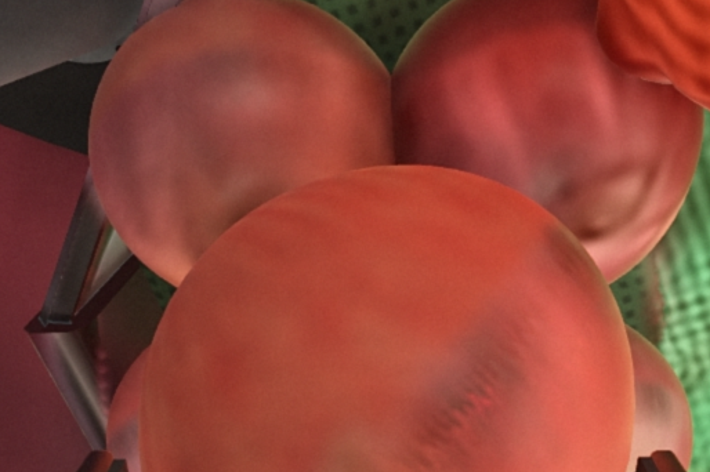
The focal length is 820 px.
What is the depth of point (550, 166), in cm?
17.5
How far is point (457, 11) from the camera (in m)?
0.186
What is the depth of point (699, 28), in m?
0.140
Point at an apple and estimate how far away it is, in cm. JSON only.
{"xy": [339, 443], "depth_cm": 10.2}
